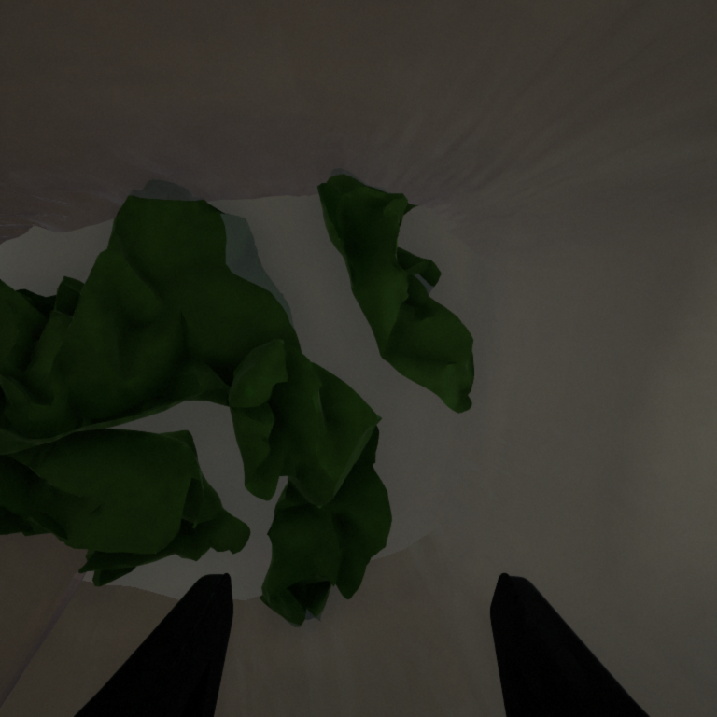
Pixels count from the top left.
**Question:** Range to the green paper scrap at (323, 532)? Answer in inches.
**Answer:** 5.1 inches

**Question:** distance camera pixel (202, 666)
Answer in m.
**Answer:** 0.073 metres

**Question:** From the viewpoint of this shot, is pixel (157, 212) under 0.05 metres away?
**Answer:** no

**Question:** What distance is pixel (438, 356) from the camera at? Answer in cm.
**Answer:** 11.3 centimetres

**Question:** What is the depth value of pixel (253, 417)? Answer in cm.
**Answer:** 8.6 centimetres

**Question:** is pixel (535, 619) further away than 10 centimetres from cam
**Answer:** no

